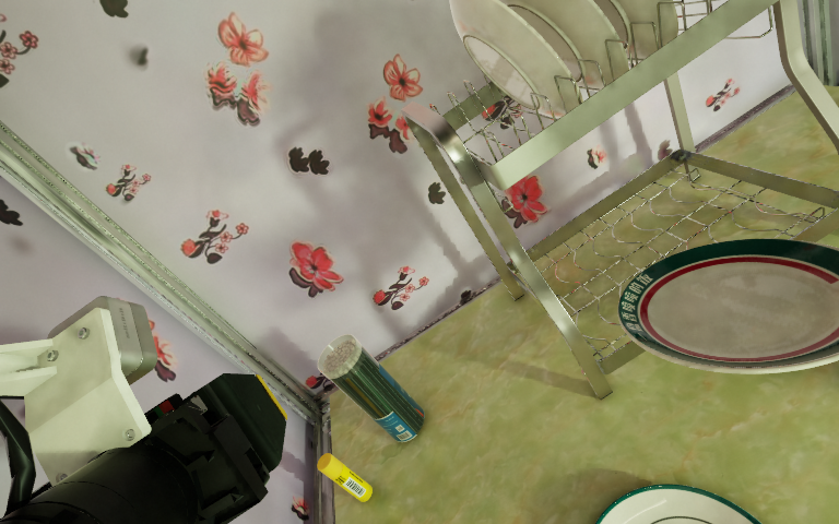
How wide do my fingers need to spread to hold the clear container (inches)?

2.6 inches

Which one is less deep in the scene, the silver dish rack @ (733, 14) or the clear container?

The silver dish rack

